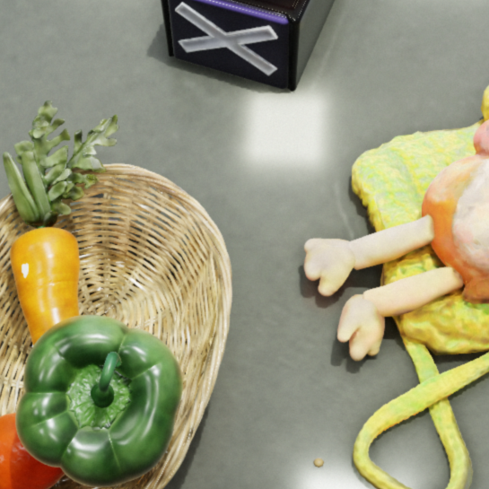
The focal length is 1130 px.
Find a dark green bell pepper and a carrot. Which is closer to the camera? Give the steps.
Dark green bell pepper: pixel (92, 398), depth: about 53.5 cm
Carrot: pixel (48, 254), depth: about 62.0 cm
Compare the depths: 53.5 < 62.0
Closer to the camera: dark green bell pepper
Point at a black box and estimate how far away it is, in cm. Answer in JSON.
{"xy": [248, 4], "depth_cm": 70.3}
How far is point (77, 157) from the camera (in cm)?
64.8
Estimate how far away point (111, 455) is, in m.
0.528
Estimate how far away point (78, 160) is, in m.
0.647
